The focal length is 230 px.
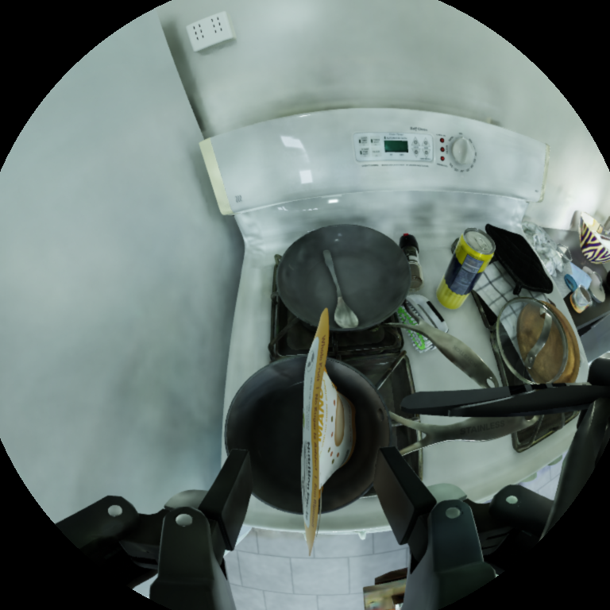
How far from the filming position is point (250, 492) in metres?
0.068

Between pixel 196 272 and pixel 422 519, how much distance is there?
0.397 metres

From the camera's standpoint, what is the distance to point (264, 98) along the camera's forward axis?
37.6cm

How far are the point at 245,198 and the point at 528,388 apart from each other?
17.04 inches

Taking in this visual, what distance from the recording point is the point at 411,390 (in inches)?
11.72

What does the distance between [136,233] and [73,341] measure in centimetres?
14.7

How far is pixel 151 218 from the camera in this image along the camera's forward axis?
0.785 ft

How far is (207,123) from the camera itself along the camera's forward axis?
16.18 inches

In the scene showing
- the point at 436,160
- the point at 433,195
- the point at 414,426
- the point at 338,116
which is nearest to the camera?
the point at 414,426

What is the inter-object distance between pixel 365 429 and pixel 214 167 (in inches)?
18.43

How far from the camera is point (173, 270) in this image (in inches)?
11.40

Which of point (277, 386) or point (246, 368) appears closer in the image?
point (277, 386)

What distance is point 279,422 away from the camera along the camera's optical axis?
0.898 feet

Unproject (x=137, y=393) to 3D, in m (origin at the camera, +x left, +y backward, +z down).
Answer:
(0.185, -0.192, 0.097)

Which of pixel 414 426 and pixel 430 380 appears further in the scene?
pixel 430 380

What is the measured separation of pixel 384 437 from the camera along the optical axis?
19.5 centimetres

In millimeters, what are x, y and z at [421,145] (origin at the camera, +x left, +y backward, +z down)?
(-203, -296, -277)
